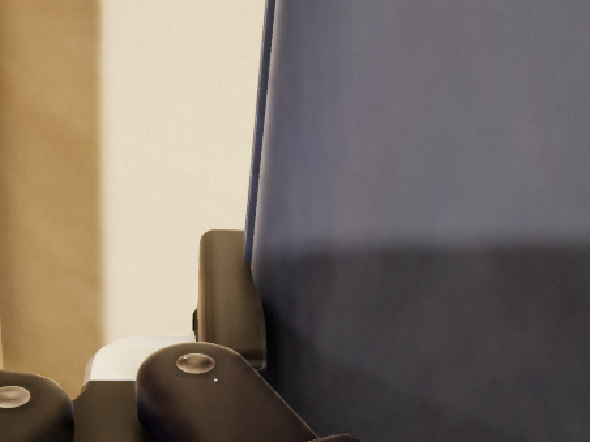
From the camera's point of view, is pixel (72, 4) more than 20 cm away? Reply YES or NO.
YES
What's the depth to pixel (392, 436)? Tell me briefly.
I'd say 14.4 cm.
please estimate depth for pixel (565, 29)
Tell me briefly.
It's about 12.6 cm away.
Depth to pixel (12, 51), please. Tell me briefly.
About 28.2 cm.
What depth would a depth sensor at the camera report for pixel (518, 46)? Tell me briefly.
The camera is 12.6 cm from pixel (518, 46).
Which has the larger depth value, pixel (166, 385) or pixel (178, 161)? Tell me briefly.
Pixel (178, 161), it's more distant.
